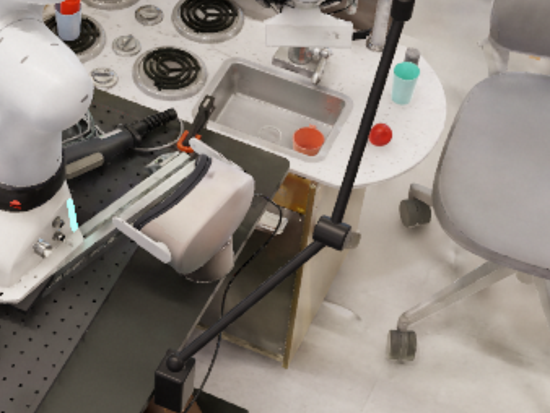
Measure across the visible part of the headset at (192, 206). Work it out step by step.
Real size ≈ 18.3 cm
Edges: (148, 251), (234, 164)
Size in the image = √((234 − 148)² + (251 − 164)²) = 122 px
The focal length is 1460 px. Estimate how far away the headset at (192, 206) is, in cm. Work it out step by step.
Depth = focal length × real size ÷ size in the image = 1460 × 18.3 ÷ 122 = 219.0 cm
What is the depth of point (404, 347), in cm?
291.8
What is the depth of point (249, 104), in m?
2.683
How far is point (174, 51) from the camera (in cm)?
263.9
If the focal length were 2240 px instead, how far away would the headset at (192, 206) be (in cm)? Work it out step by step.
Depth = focal length × real size ÷ size in the image = 2240 × 18.3 ÷ 122 = 336.0 cm
